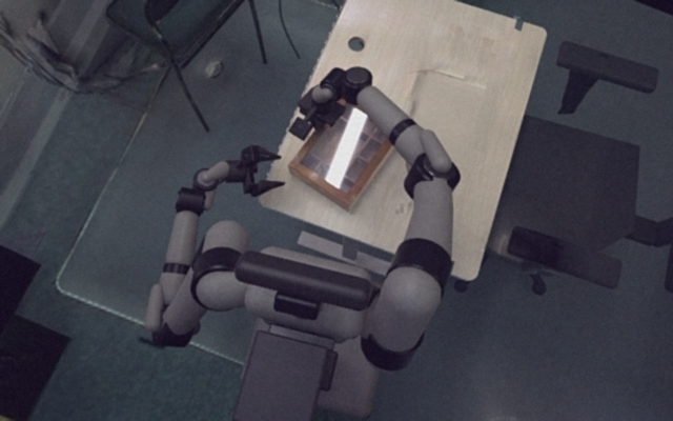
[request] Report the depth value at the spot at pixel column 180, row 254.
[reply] around 105.3 cm
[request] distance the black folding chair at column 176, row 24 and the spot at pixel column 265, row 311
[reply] around 131.9 cm
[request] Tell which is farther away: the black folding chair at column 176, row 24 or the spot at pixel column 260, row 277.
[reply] the black folding chair at column 176, row 24
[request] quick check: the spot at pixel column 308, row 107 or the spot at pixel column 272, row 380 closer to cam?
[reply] the spot at pixel column 272, row 380
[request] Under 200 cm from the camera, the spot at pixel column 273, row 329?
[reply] yes
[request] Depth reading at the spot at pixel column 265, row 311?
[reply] around 73.8 cm
